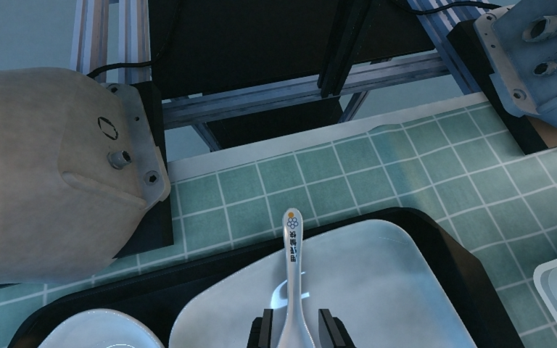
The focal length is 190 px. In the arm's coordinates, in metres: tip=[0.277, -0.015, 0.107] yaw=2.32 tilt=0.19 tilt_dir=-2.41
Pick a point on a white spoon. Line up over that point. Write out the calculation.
White spoon: at (297, 337)
Going straight down, the gripper lands at: (292, 305)
Offset right in the picture ≈ 0.005 m
Offset up in the picture ≈ -0.027 m
Picture right, in the arm's axes = (cos(yaw), sin(yaw)) = (cos(2.32), sin(2.32)) = (-0.681, 0.732)
Picture up, in the arm's axes = (-sin(yaw), cos(yaw)) = (-0.732, -0.681)
Move = offset right × picture right + offset up × picture up = 0.005 × (-0.681, 0.732) + (-0.027) × (-0.732, -0.681) = (0.016, 0.022) m
Target = tip + move = (0.277, -0.015) + (0.016, 0.022) = (0.293, 0.007) m
Distance to move = √(0.016² + 0.022²) = 0.027 m
Lined up to begin with (within 0.02 m)? 0.027 ≥ 0.02, so no
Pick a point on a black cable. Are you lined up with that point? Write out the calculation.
Black cable: at (145, 63)
Going straight down, the gripper lands at: (292, 305)
Offset right in the picture ≈ -0.219 m
Offset up in the picture ≈ 0.312 m
Picture right, in the arm's axes = (cos(yaw), sin(yaw)) = (cos(2.32), sin(2.32)) = (-0.681, 0.732)
Picture up, in the arm's axes = (-sin(yaw), cos(yaw)) = (-0.732, -0.681)
Move = offset right × picture right + offset up × picture up = -0.219 × (-0.681, 0.732) + 0.312 × (-0.732, -0.681) = (-0.079, -0.373) m
Target = tip + move = (0.277, -0.015) + (-0.079, -0.373) = (0.198, -0.388) m
Distance to move = √((-0.079)² + (-0.373)²) = 0.381 m
Lined up (within 0.02 m)? 0.381 ≥ 0.02, so no
